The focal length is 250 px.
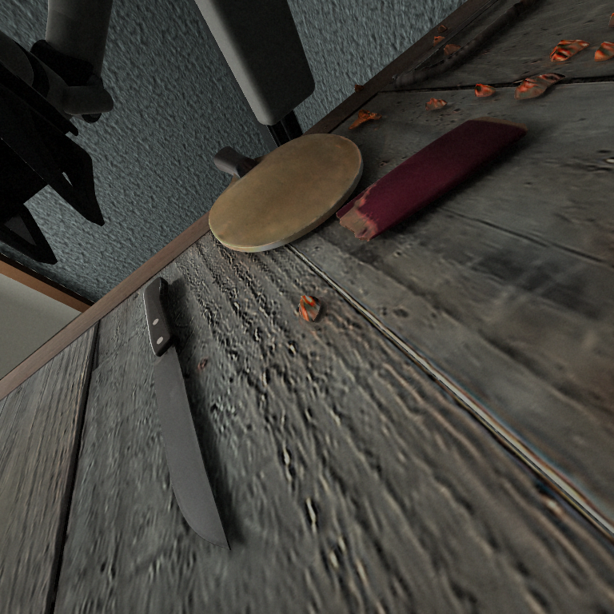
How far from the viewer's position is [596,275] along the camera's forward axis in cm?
9.6

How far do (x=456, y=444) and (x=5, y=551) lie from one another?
256 mm

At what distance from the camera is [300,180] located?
8.79 inches

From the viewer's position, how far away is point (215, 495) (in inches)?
4.42

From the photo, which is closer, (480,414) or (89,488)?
(480,414)

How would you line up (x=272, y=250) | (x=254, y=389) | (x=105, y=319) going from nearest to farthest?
(x=254, y=389) < (x=272, y=250) < (x=105, y=319)

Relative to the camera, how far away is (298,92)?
2.129ft

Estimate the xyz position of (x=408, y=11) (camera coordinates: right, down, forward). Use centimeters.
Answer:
(50.7, -146.9, 124.0)

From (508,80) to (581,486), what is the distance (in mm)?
261

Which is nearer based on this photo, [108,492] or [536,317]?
[536,317]

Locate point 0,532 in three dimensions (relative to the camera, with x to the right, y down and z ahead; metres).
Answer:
(-0.194, 0.143, 0.158)

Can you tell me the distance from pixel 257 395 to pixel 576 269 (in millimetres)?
151

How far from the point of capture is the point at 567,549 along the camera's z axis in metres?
0.065

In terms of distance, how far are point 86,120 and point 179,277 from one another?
1.402ft

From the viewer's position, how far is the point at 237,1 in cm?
51.0

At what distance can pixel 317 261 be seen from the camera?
0.171 m

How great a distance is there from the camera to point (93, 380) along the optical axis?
0.210 meters
